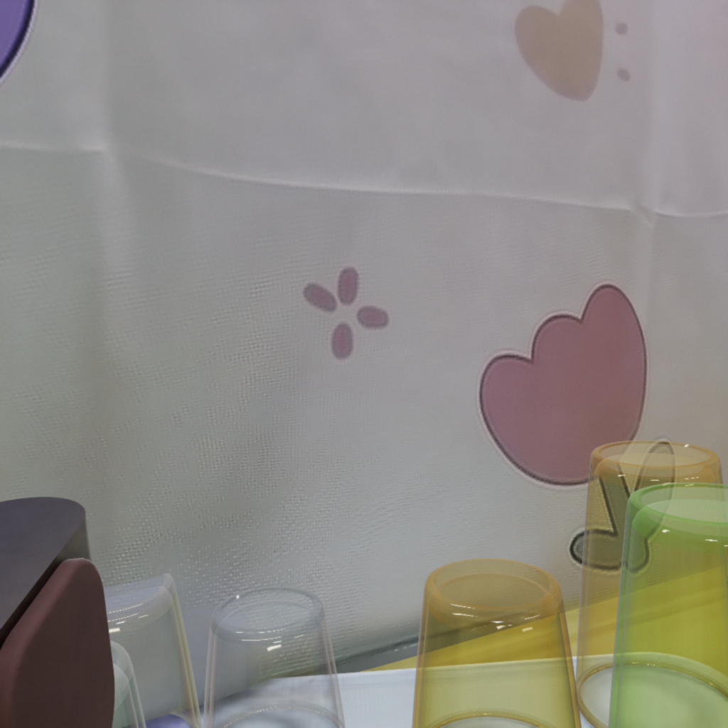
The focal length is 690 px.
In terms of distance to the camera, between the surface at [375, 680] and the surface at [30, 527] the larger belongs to the surface at [375, 680].
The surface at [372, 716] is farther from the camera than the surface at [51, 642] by 293 millimeters.
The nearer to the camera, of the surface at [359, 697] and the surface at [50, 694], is the surface at [50, 694].
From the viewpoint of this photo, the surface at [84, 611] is 89 millimeters away.
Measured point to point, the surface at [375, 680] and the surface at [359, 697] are 16 millimeters apart.
